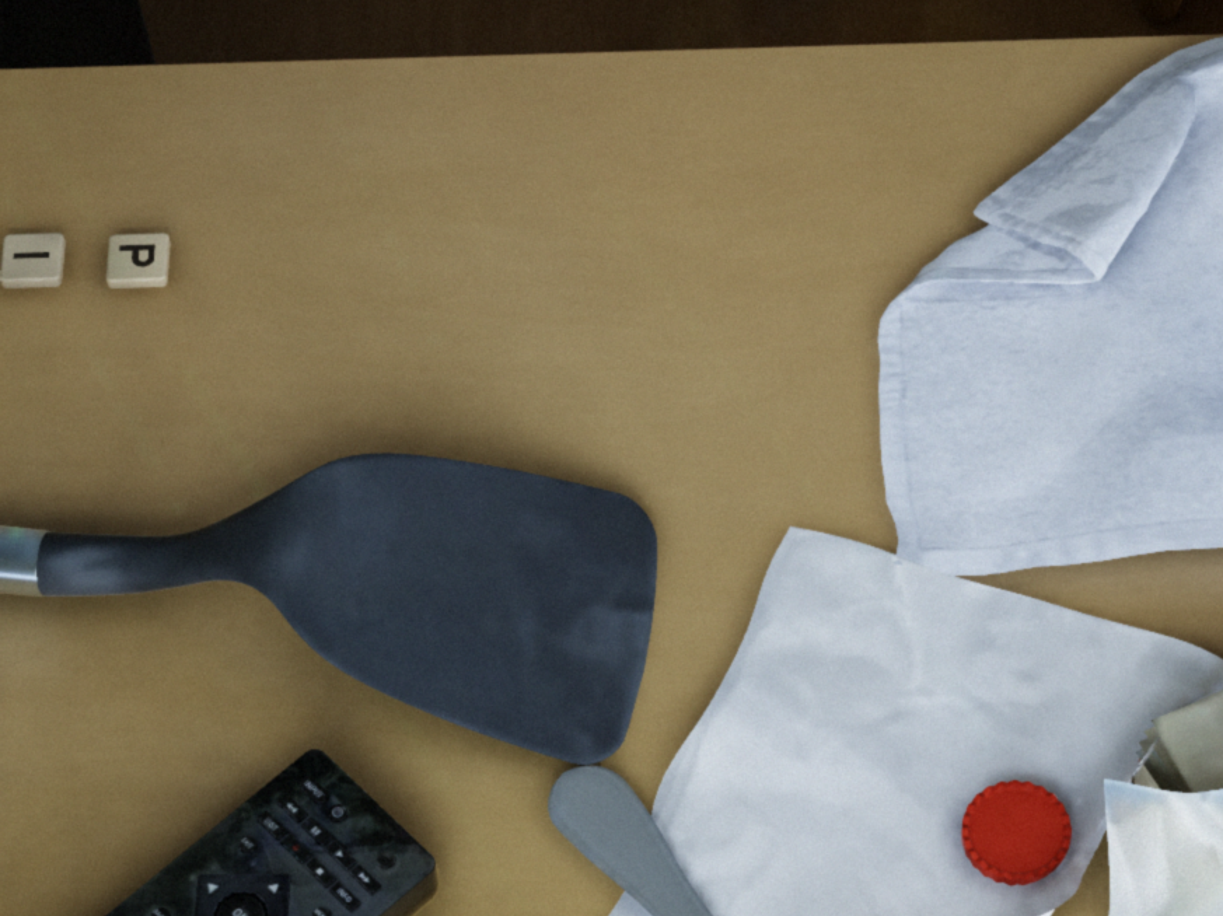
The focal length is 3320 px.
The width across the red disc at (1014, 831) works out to 1.3 inches.
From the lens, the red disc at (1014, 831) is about 37.8 inches away.
